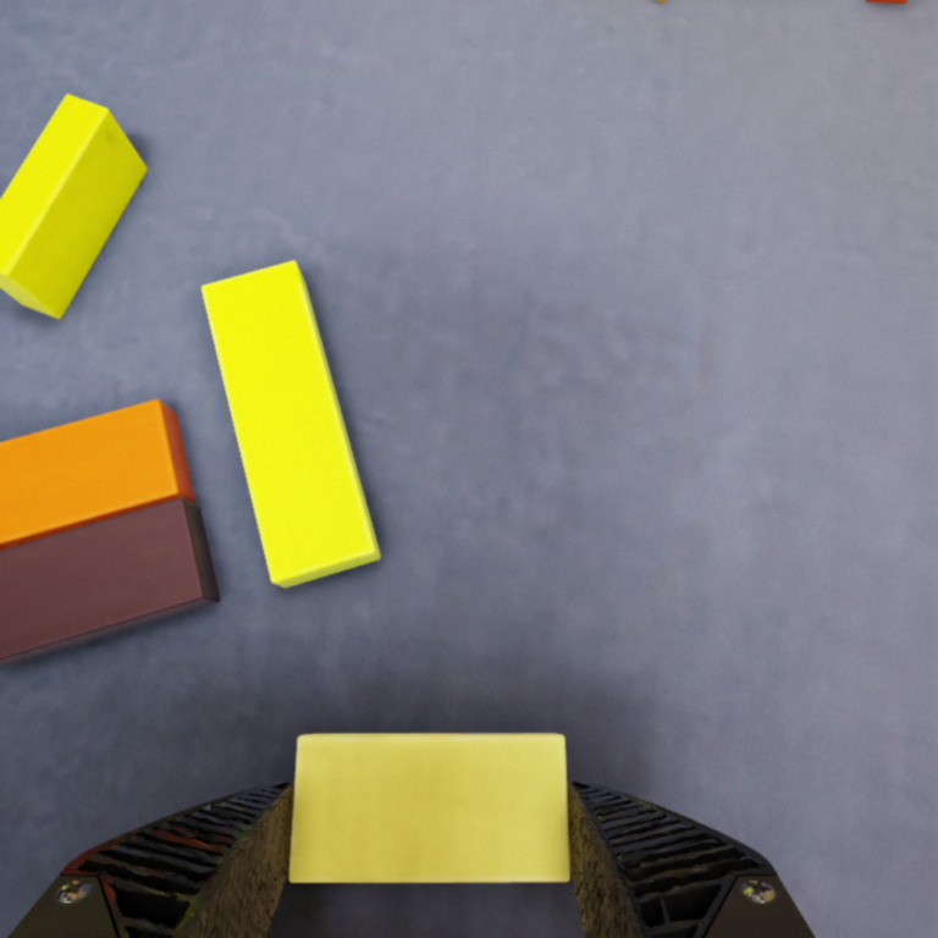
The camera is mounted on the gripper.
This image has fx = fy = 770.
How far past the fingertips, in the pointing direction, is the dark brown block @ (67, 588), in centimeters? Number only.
2.8
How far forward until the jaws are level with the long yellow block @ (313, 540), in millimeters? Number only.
32
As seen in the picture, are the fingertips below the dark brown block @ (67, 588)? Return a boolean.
True
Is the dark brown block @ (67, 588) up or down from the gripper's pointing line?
up
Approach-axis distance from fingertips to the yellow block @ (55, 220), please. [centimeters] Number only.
5.3
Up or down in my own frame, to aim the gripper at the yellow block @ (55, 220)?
up
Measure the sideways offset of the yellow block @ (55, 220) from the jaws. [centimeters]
left 10.9
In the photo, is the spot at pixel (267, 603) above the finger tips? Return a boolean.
True
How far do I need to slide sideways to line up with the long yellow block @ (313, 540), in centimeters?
left 3.3
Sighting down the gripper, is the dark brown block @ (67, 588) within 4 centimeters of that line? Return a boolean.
False
